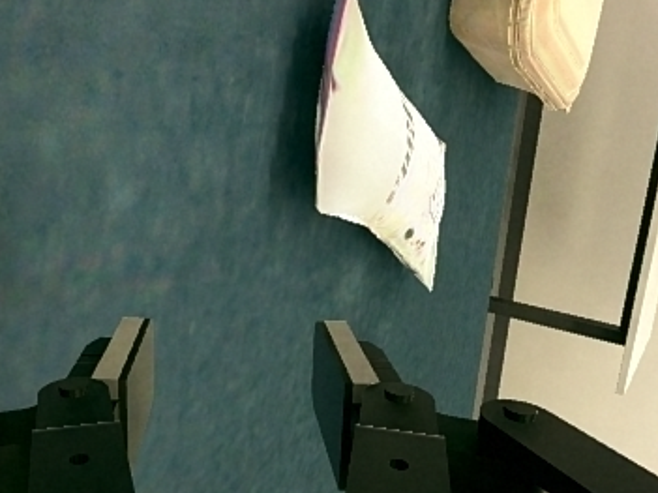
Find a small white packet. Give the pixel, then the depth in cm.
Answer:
[366, 134], 33.1 cm

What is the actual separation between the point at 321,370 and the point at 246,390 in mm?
204

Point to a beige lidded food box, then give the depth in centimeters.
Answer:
[550, 47], 46.5 centimeters

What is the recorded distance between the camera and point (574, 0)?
0.486 metres

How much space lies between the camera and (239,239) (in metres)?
0.308

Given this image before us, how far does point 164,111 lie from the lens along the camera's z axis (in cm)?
24.8

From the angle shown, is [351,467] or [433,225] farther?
[433,225]

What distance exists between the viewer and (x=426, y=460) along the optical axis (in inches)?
3.39

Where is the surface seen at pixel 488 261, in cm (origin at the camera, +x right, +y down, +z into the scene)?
(15.7, 1.5, 68.9)

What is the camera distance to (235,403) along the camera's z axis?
13.13 inches

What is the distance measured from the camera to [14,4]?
7.22 inches

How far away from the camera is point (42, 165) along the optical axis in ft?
0.666

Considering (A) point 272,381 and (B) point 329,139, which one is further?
(A) point 272,381

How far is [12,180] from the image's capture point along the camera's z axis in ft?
0.637

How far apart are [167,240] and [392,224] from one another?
0.533 ft

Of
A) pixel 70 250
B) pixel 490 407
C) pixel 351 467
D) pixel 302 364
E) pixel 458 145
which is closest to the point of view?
pixel 351 467

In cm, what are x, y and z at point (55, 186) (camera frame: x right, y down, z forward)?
(-9.3, -2.0, 20.9)

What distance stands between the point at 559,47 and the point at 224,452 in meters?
0.359
